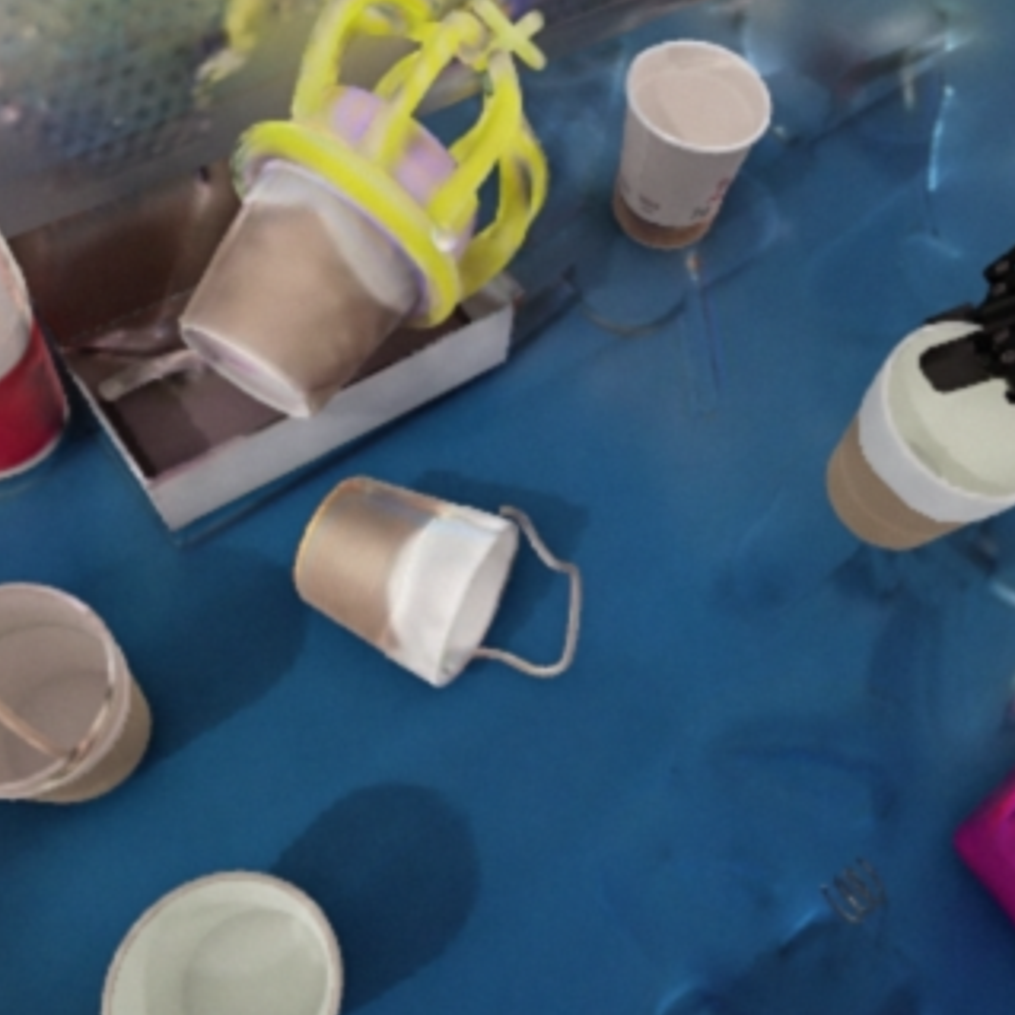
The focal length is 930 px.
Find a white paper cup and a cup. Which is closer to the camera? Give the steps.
White paper cup: pixel (682, 154), depth ~ 42.1 cm
Cup: pixel (322, 208), depth ~ 32.4 cm
Comparison: 32.4 < 42.1
Closer: cup
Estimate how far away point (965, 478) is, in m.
0.363
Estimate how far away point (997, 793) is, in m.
0.394
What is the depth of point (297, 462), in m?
0.403
